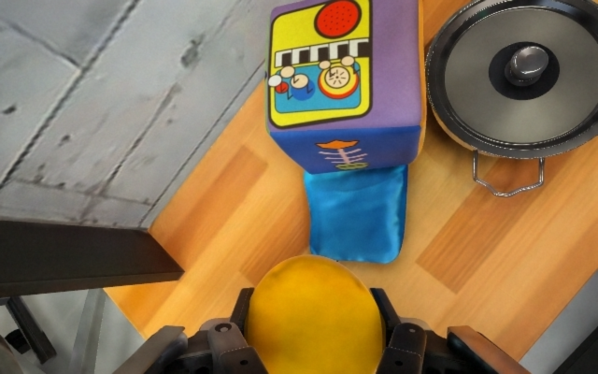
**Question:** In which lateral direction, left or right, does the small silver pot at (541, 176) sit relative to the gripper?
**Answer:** right

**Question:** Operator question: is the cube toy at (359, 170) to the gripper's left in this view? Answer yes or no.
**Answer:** No.

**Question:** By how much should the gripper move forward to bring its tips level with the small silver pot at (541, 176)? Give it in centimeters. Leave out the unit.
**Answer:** 1.2

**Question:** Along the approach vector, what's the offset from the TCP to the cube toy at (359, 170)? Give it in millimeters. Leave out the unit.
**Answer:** 59

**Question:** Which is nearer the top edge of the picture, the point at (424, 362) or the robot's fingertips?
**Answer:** The robot's fingertips.

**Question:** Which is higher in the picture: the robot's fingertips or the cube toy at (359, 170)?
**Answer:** The cube toy at (359, 170).

